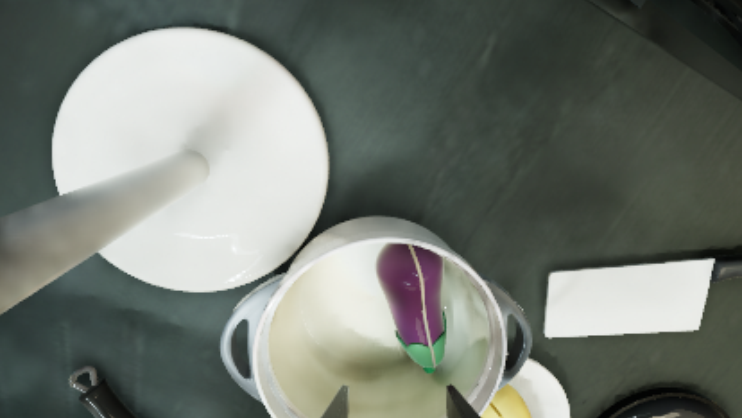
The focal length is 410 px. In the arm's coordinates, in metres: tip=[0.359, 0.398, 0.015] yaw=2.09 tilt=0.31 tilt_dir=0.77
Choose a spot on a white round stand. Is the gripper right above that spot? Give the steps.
White round stand: pixel (187, 117)
Spot straight below the gripper: (380, 298)
Error right in the picture ≈ -0.097 m
Error up in the picture ≈ 0.108 m
Picture right, in the arm's axes = (cos(yaw), sin(yaw)) = (cos(2.09), sin(2.09)) = (-0.496, 0.868)
Picture up, in the arm's axes = (-sin(yaw), cos(yaw)) = (-0.868, -0.496)
Move = error right × picture right + error up × picture up = -0.097 × (-0.496, 0.868) + 0.108 × (-0.868, -0.496) = (-0.046, -0.138) m
New position = tip + move = (0.359, 0.398) + (-0.046, -0.138) = (0.313, 0.260) m
Distance to move = √((-0.046)² + (-0.138)²) = 0.145 m
Lined up (within 0.02 m)? 0.145 ≥ 0.02, so no
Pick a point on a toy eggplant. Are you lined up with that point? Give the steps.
Toy eggplant: pixel (425, 320)
Spot straight below the gripper: (380, 298)
Error right in the picture ≈ 0.020 m
Error up in the picture ≈ 0.006 m (measured parallel to the ground, though from here the point appears below the landing spot)
Picture right, in the arm's axes = (cos(yaw), sin(yaw)) = (cos(2.09), sin(2.09)) = (-0.496, 0.868)
Picture up, in the arm's axes = (-sin(yaw), cos(yaw)) = (-0.868, -0.496)
Move = error right × picture right + error up × picture up = 0.020 × (-0.496, 0.868) + 0.006 × (-0.868, -0.496) = (-0.015, 0.014) m
New position = tip + move = (0.359, 0.398) + (-0.015, 0.014) = (0.344, 0.412) m
Distance to move = √((-0.015)² + 0.014²) = 0.021 m
Lined up (within 0.02 m)? 0.021 ≥ 0.02, so no
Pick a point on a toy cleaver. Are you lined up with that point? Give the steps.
Toy cleaver: pixel (599, 300)
Spot straight below the gripper: (380, 298)
Error right in the picture ≈ 0.132 m
Error up in the picture ≈ -0.004 m
Picture right, in the arm's axes = (cos(yaw), sin(yaw)) = (cos(2.09), sin(2.09)) = (-0.496, 0.868)
Picture up, in the arm's axes = (-sin(yaw), cos(yaw)) = (-0.868, -0.496)
Move = error right × picture right + error up × picture up = 0.132 × (-0.496, 0.868) + (-0.004) × (-0.868, -0.496) = (-0.062, 0.117) m
New position = tip + move = (0.359, 0.398) + (-0.062, 0.117) = (0.297, 0.515) m
Distance to move = √((-0.062)² + 0.117²) = 0.132 m
Lined up (within 0.02 m)? 0.132 ≥ 0.02, so no
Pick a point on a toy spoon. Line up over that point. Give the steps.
Toy spoon: pixel (101, 395)
Spot straight below the gripper: (380, 298)
Error right in the picture ≈ -0.156 m
Error up in the picture ≈ -0.046 m
Picture right, in the arm's axes = (cos(yaw), sin(yaw)) = (cos(2.09), sin(2.09)) = (-0.496, 0.868)
Picture up, in the arm's axes = (-sin(yaw), cos(yaw)) = (-0.868, -0.496)
Move = error right × picture right + error up × picture up = -0.156 × (-0.496, 0.868) + (-0.046) × (-0.868, -0.496) = (0.117, -0.113) m
New position = tip + move = (0.359, 0.398) + (0.117, -0.113) = (0.476, 0.285) m
Distance to move = √(0.117² + (-0.113)²) = 0.163 m
Lined up already (within 0.02 m)? 0.163 ≥ 0.02, so no
